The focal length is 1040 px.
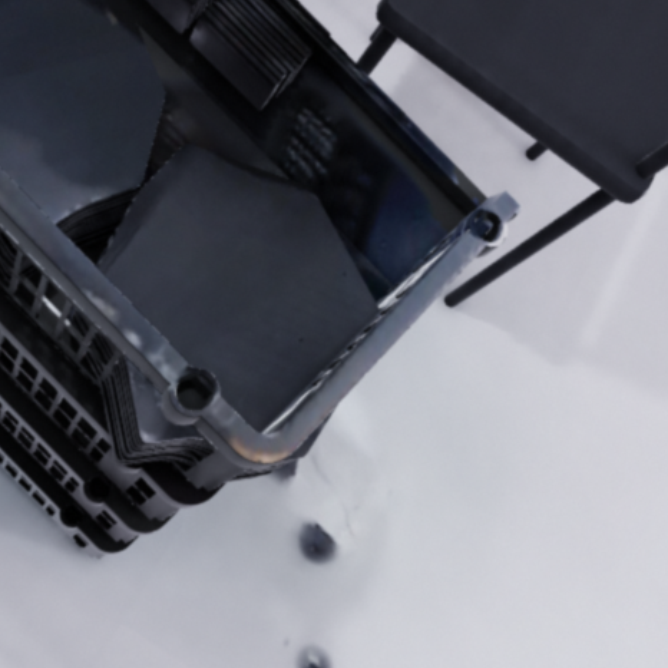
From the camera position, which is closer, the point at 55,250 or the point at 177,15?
the point at 55,250

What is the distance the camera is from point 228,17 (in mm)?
837

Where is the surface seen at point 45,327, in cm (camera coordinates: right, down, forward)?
(-22.0, -0.5, 78.5)

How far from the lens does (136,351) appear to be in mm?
633

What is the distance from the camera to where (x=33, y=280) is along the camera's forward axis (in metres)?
0.798

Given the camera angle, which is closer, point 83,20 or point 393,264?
point 83,20

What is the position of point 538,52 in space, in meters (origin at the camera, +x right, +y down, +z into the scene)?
(0.229, -0.317, 1.179)

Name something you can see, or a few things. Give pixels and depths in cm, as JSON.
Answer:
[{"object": "black crate", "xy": [399, 187], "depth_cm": 88.7}]

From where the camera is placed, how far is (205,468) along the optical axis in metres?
0.750

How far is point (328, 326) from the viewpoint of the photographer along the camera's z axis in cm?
76.4

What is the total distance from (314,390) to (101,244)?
25.8cm

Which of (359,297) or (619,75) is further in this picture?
(619,75)

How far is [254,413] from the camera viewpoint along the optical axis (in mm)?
727

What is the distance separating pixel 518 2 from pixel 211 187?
588 mm

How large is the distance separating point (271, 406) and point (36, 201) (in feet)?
0.714

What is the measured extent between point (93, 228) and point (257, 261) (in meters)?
0.138

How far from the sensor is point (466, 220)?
753 mm

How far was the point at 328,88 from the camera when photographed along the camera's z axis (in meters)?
0.876
